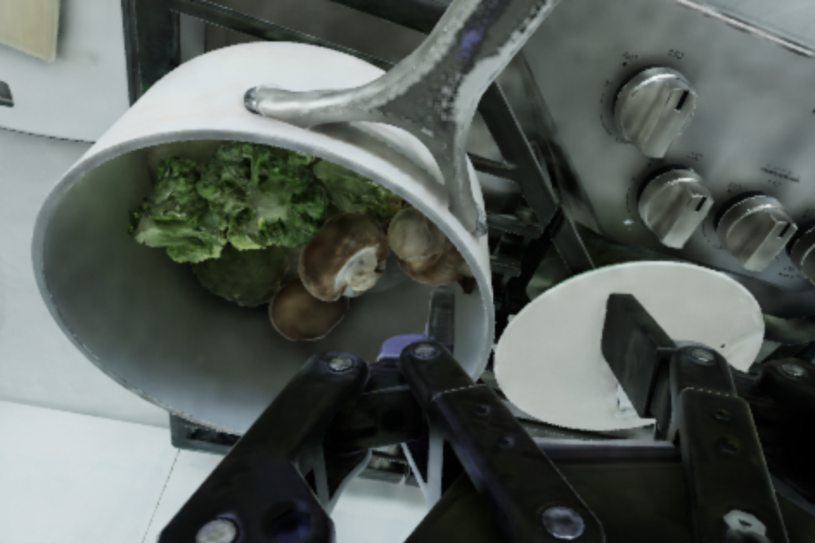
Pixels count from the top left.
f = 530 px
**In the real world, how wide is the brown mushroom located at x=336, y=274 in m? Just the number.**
0.06

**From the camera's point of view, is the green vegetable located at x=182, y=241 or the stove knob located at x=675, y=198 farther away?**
stove knob

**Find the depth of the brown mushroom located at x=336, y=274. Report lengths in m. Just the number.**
0.29

